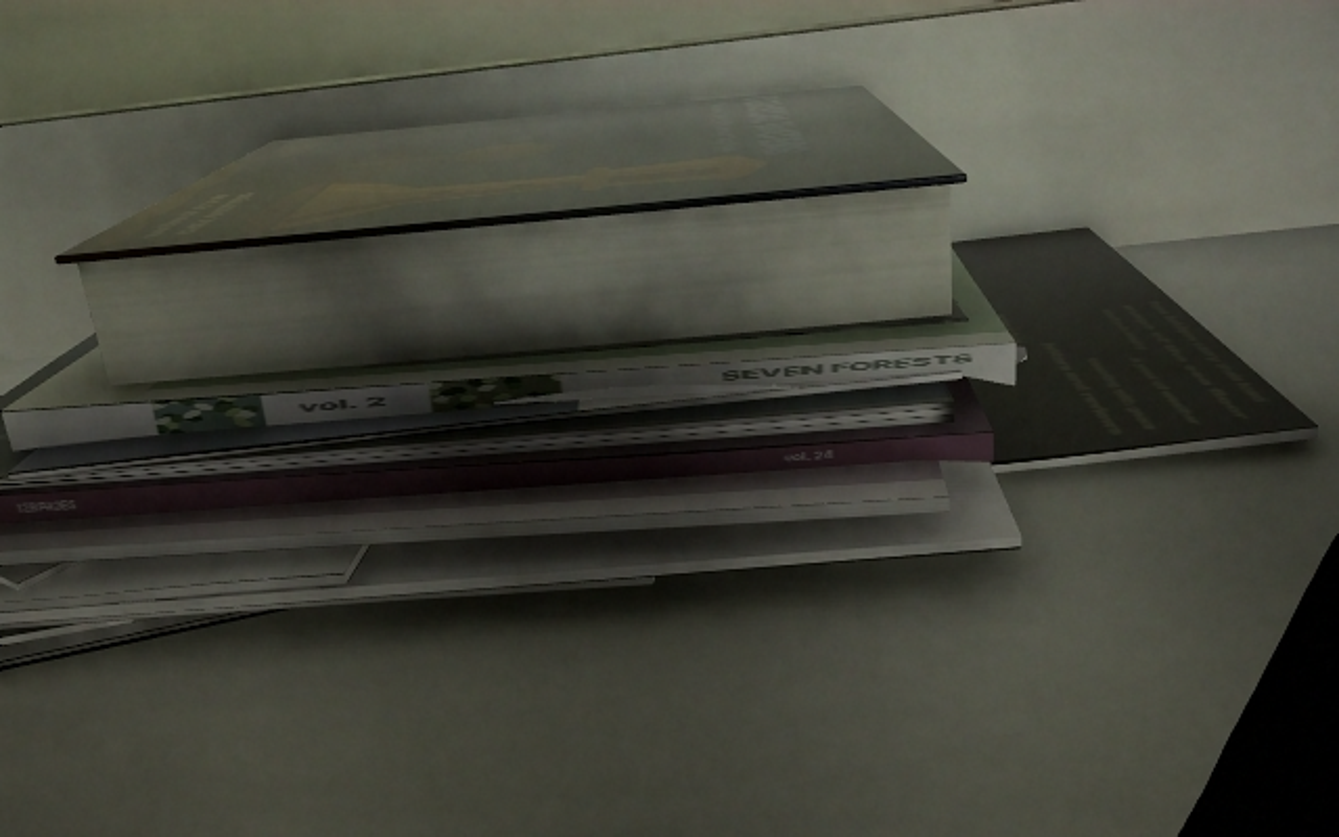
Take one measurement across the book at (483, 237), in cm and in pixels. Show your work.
True span ≈ 22.9 cm
Opposite edges: (79, 270), (949, 200)
Apparent span = sqrt((949 - 79)^2 + (270 - 200)^2) = 873 px
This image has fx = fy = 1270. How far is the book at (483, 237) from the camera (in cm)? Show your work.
Depth = focal length * true span / apparent span = 1270 * 22.9 / 873 = 33.3 cm
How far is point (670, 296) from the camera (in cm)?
33.7
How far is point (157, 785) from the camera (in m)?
0.261
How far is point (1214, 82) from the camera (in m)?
0.507
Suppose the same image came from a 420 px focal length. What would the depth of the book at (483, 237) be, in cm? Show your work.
Depth = focal length * true span / apparent span = 420 * 22.9 / 873 = 11.0 cm
